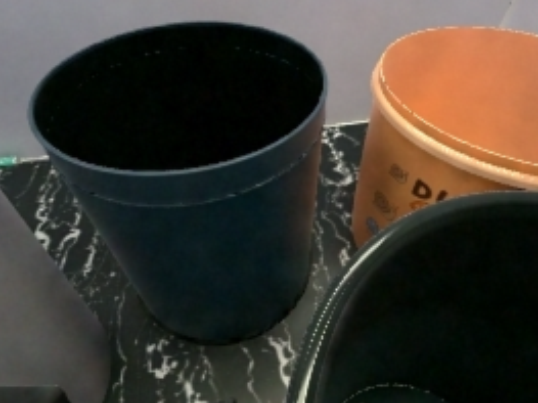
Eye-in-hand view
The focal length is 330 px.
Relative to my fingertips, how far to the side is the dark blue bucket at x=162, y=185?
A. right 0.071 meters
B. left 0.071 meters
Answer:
B. left 0.071 meters
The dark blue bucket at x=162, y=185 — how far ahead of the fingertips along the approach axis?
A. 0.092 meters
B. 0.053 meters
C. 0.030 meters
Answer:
A. 0.092 meters
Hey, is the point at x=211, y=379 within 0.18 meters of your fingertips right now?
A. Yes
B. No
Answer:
B. No
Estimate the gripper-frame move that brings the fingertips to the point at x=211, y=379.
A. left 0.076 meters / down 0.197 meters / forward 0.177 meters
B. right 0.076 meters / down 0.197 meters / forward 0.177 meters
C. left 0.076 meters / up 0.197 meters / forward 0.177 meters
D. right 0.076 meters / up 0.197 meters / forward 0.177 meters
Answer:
A. left 0.076 meters / down 0.197 meters / forward 0.177 meters
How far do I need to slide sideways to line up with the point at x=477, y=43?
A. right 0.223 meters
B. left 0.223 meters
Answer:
A. right 0.223 meters
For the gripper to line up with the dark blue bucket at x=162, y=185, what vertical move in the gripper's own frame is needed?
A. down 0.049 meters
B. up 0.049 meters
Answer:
B. up 0.049 meters
